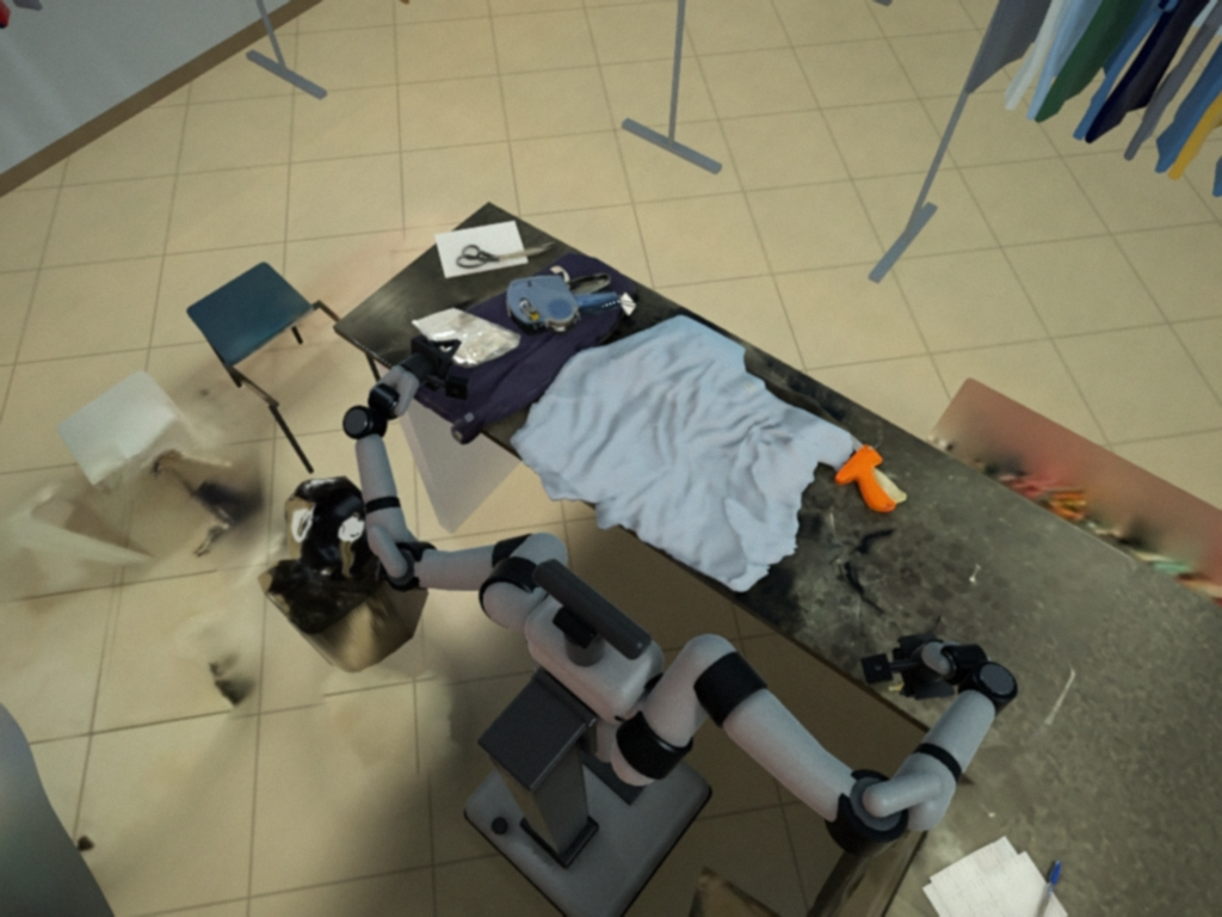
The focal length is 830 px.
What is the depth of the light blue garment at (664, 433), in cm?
172.3
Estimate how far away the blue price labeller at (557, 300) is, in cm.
187.5
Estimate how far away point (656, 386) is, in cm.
173.4
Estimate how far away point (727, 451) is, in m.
1.667
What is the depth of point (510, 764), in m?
1.203
